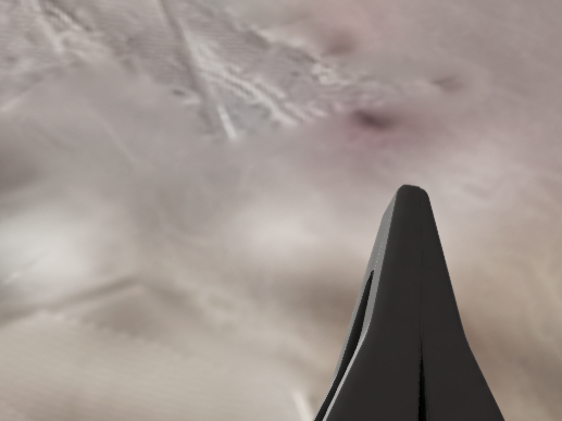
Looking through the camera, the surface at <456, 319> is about 28.0 cm away.
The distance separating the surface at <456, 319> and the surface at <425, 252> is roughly 1.4 cm.
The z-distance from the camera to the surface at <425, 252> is 28.9 cm.
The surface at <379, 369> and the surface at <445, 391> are 1.1 cm apart.
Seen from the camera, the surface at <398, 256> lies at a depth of 28.7 cm.
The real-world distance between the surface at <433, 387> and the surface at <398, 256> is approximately 2.7 cm.
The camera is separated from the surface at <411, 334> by 27.6 cm.
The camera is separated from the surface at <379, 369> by 27.0 cm.
